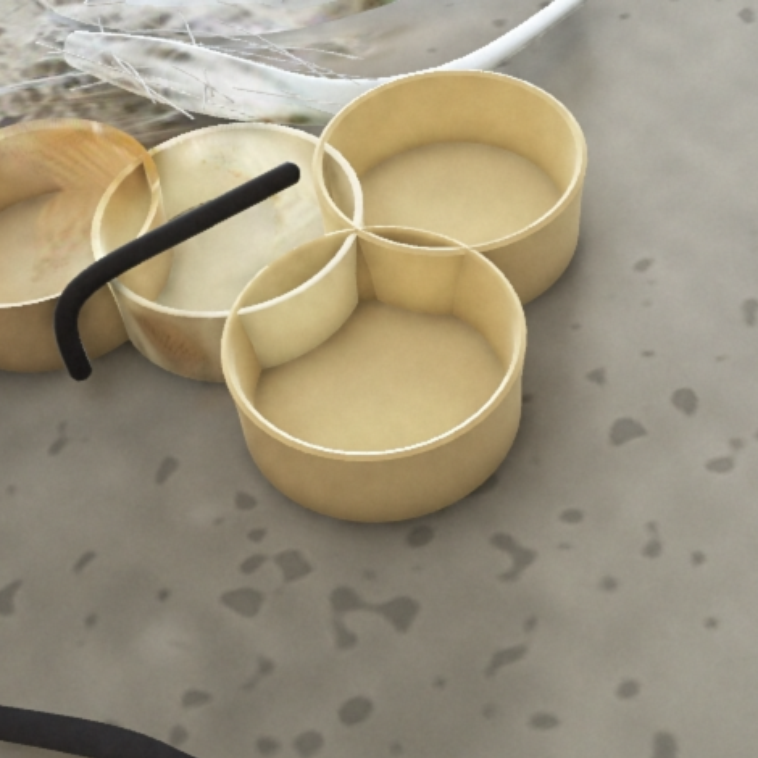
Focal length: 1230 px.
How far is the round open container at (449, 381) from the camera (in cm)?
64.0
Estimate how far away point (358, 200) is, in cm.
72.0
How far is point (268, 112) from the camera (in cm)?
83.3
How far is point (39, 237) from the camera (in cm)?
80.9
